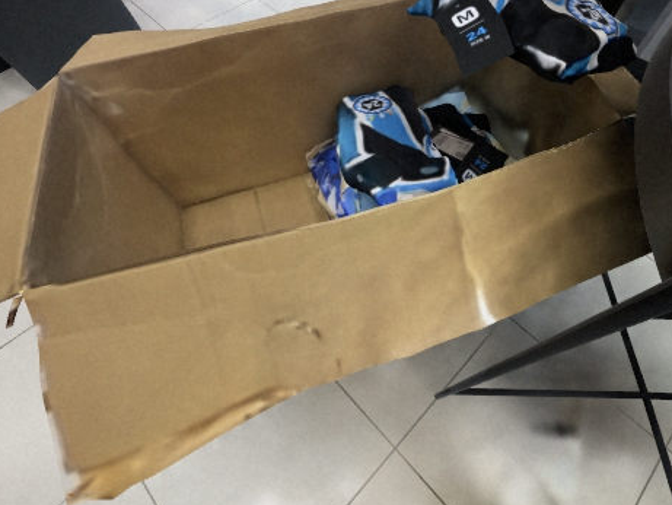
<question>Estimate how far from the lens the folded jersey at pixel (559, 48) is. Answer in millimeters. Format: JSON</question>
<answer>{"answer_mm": 291}</answer>
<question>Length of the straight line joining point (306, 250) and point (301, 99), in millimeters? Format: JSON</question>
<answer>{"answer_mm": 377}</answer>
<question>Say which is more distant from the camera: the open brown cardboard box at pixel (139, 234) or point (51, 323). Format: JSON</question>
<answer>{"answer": "open brown cardboard box at pixel (139, 234)"}</answer>
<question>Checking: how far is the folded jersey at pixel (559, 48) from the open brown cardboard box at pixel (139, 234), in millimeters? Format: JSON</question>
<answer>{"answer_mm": 580}</answer>
